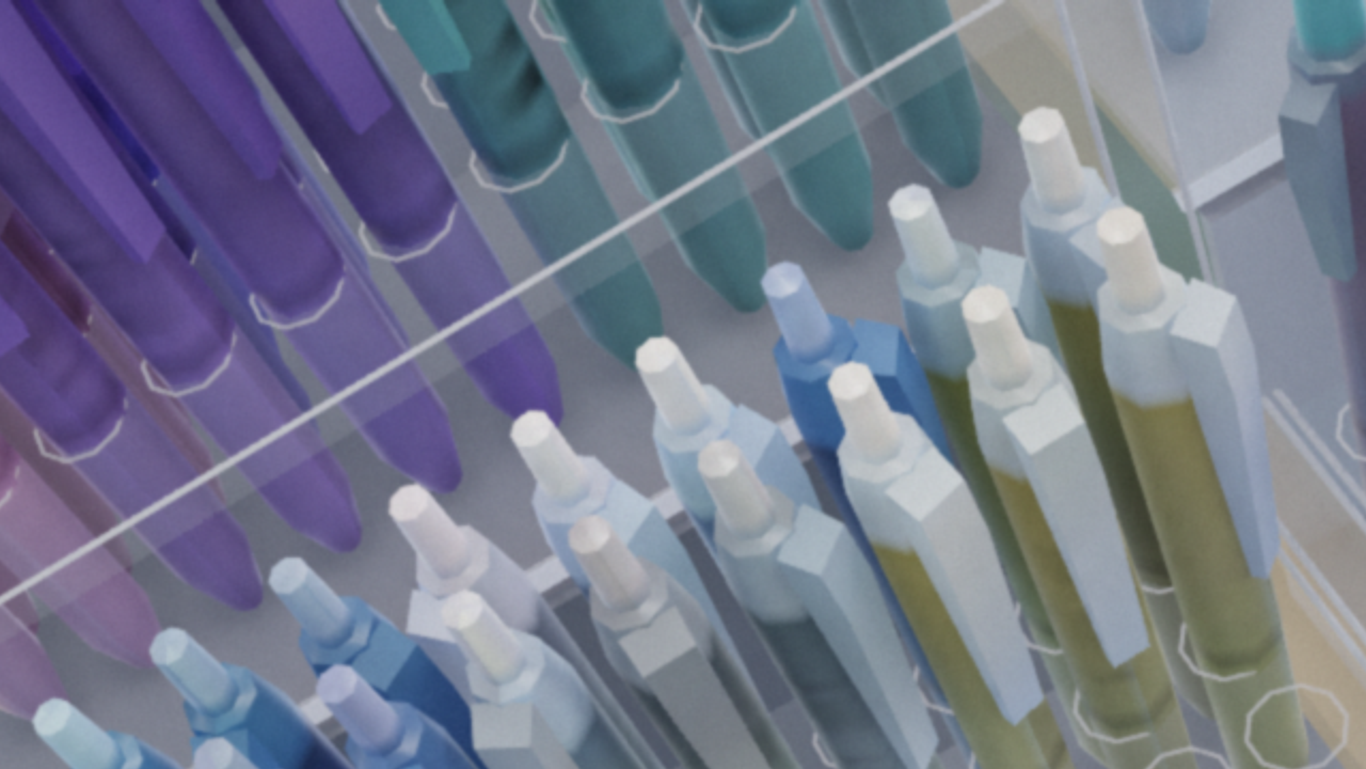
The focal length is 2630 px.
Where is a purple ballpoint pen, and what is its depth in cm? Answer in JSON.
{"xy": [184, 327], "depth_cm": 31.5}
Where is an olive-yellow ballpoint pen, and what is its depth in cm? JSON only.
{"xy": [1185, 409], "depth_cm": 29.2}
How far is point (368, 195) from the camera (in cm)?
31.0
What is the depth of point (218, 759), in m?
0.29
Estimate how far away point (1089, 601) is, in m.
0.31
